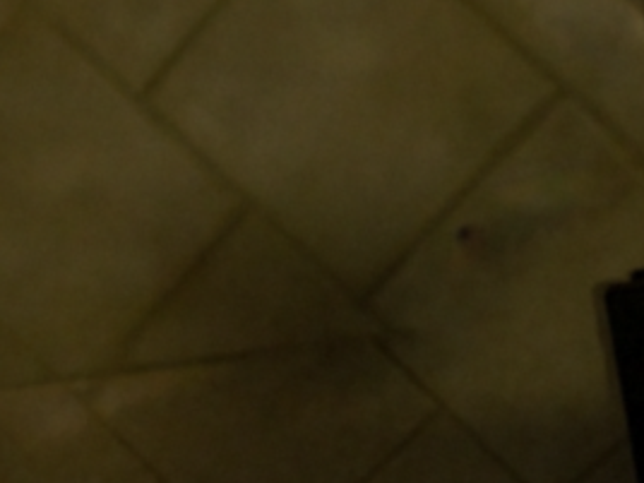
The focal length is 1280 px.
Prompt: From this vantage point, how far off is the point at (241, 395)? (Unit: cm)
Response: 139.0 cm or so.

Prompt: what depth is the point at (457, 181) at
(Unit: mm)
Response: I'd say 1260 mm.

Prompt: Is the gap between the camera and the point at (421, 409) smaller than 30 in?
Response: No

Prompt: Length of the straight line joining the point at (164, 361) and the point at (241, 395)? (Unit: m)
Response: I'd say 0.091 m.

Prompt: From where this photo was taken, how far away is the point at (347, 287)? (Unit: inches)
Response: Maybe 52.1 in.

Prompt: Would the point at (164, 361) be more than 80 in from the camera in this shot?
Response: No

